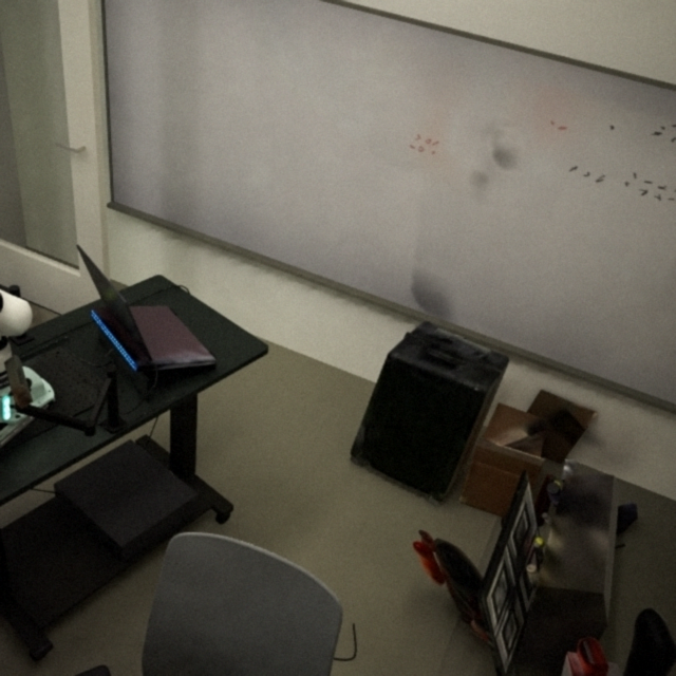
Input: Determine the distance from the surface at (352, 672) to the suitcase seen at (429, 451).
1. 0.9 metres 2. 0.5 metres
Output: 1.
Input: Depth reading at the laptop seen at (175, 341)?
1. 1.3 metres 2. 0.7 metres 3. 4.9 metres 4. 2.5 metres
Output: 4.
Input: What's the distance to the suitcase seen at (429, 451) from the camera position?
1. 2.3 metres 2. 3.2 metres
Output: 2.
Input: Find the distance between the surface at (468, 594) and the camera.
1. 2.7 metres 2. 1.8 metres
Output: 1.
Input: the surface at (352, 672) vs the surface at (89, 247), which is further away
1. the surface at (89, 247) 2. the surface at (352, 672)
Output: 1.
